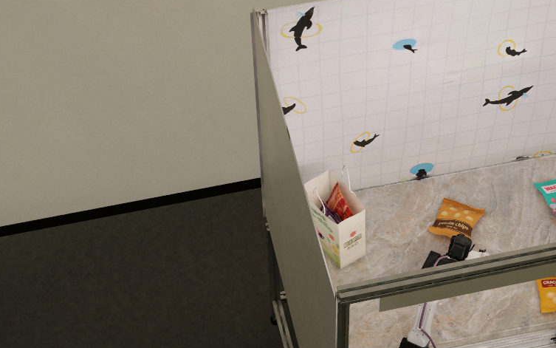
distance from camera to the surface at (304, 7) (metres)	3.5
the surface at (379, 303) camera distance (metres)	2.8
nearer of the surface at (302, 58) and the surface at (272, 243)	surface at (302, 58)
lens-to-orange snack bag at pixel (463, 215) distance (metres)	4.0
